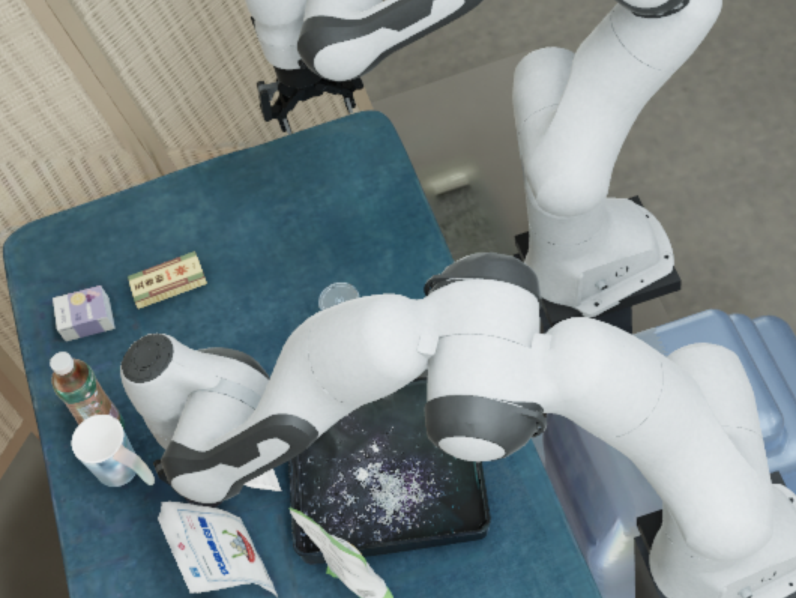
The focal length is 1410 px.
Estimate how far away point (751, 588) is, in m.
1.807
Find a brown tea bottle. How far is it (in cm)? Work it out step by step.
Position in the image: (93, 400)
Opposite edges: (70, 412), (103, 391)
Apparent size = √((103 - 70)² + (412 - 391)²) = 39 px
Actual size ≈ 5.6 cm
Depth = focal length · actual size / apparent size = 1410 · 5.6 / 39 = 202.5 cm
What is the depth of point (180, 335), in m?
2.241
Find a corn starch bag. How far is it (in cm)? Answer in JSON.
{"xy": [334, 550], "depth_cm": 183.8}
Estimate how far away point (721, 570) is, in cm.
174.8
